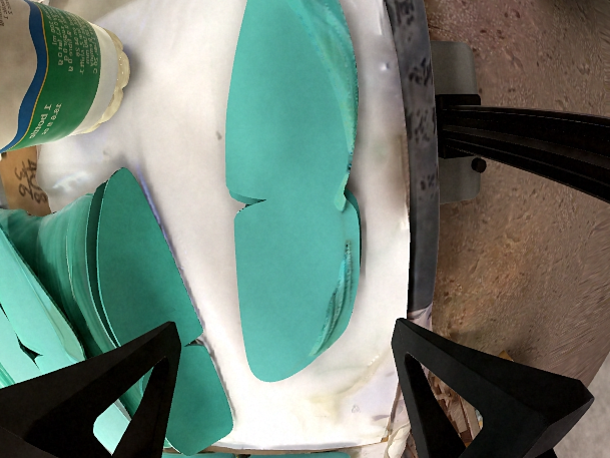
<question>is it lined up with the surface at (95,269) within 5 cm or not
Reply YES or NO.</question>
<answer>NO</answer>
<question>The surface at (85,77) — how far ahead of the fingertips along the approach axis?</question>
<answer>2.3 cm</answer>
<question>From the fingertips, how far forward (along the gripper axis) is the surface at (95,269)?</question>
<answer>3.9 cm</answer>
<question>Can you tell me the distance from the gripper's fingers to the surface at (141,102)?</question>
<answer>14.3 cm</answer>
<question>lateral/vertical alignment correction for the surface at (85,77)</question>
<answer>Left: 8.3 cm, up: 10.4 cm</answer>
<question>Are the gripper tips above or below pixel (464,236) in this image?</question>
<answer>Below</answer>
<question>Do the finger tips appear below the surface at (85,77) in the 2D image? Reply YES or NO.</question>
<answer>YES</answer>
